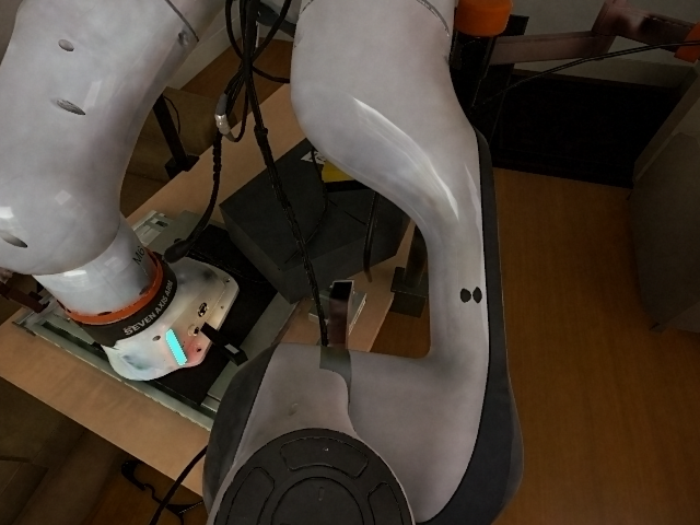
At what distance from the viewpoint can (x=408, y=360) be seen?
0.790ft

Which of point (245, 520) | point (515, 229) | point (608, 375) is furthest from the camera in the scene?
point (515, 229)

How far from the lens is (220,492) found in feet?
0.42

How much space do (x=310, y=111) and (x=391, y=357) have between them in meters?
0.17

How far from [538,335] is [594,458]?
1.427 ft

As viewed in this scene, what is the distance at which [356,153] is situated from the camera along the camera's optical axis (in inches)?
9.27

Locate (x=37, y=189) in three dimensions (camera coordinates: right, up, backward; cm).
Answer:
(-21.7, 5.1, -25.1)

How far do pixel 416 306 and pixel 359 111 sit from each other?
0.54 meters

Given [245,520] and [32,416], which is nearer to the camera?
[245,520]

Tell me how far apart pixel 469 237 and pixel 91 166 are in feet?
0.94

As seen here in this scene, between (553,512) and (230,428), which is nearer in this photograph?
(230,428)

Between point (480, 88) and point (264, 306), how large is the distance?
57.2 cm

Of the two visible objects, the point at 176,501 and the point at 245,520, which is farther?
the point at 176,501

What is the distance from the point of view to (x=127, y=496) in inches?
43.09

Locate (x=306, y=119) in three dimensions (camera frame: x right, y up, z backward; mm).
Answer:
(-28, 94, -242)

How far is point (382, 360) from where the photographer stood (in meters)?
0.23

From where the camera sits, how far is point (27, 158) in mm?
254

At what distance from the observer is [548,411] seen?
1278 millimetres

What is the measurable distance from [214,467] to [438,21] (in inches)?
11.04

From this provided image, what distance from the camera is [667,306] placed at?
1.34 metres

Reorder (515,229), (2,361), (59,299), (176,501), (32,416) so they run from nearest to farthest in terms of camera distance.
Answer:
(59,299) → (2,361) → (32,416) → (176,501) → (515,229)

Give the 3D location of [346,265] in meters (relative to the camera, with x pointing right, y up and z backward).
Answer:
(-0.006, -0.004, -0.617)

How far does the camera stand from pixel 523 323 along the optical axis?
1492 millimetres
